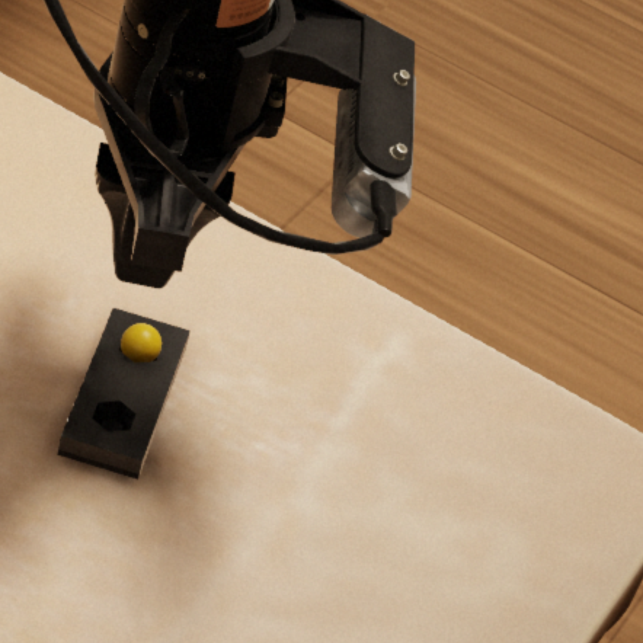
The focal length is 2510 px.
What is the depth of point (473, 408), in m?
1.128
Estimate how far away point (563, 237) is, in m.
2.389
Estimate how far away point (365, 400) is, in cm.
111.9
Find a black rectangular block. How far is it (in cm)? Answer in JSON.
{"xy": [122, 429], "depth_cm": 107.3}
